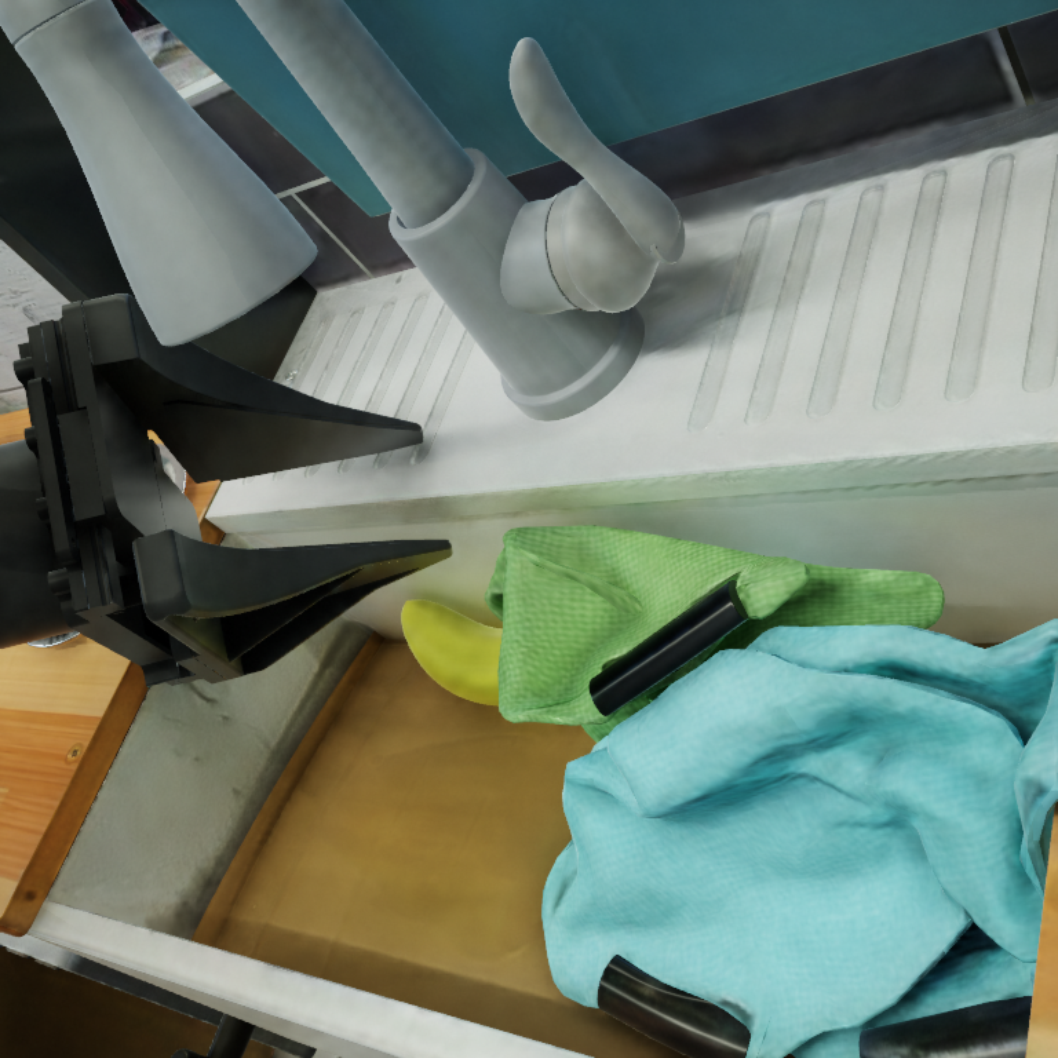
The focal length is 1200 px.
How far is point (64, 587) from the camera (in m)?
0.302
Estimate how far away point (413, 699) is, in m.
0.488
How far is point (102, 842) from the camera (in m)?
0.426
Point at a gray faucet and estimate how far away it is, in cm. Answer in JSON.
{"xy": [627, 208], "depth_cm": 30.7}
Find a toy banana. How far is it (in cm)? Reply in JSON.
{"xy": [459, 641], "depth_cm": 45.0}
